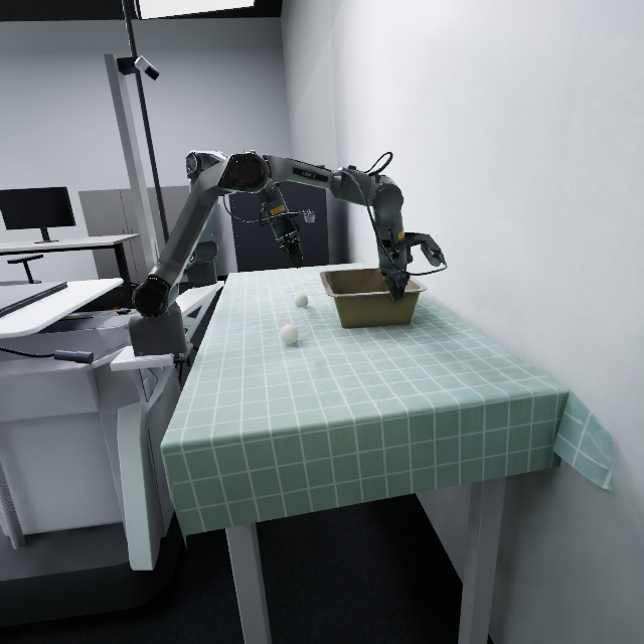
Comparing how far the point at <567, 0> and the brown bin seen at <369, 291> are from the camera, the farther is the brown bin seen at <369, 291>.
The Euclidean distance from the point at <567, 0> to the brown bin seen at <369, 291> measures 28.7 inches.
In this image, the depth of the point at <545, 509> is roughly 27.2 inches.
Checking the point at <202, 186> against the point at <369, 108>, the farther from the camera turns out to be the point at <369, 108>.
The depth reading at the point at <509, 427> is 23.7 inches.
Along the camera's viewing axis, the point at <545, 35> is 23.0 inches out.
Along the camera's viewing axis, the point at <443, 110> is 36.2 inches out.
